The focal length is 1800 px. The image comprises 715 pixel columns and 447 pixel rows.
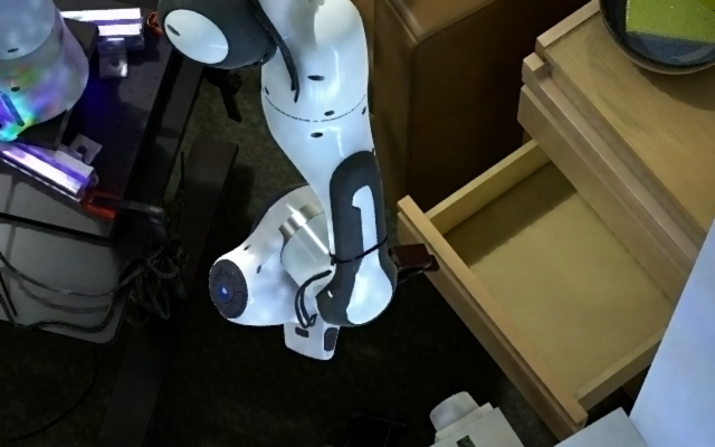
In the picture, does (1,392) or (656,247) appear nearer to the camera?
(656,247)

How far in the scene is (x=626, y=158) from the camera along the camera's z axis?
228.1 cm

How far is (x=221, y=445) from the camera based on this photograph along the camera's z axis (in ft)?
9.41

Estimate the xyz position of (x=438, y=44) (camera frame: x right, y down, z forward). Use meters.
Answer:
(0.107, -0.237, 2.382)

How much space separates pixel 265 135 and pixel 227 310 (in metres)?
1.06

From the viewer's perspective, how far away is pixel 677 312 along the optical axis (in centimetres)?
172.2

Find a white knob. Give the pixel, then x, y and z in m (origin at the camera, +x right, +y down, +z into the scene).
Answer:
[447,407], at (0.113, 0.231, 2.256)

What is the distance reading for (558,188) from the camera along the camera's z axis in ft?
8.44

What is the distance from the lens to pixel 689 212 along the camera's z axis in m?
2.21

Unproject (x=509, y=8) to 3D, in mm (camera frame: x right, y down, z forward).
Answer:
(204, -288, 2411)

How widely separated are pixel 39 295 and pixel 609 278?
2.669 feet

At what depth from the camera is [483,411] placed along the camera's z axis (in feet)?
7.37

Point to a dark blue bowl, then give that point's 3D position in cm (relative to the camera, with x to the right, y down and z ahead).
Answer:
(612, 22), at (32.3, -25.4, 227.9)

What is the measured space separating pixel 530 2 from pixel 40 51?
2.303 feet

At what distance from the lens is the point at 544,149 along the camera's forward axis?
8.059 feet

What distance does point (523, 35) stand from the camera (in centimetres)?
250.8

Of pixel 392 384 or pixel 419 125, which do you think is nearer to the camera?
pixel 419 125

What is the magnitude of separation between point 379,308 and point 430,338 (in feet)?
3.04
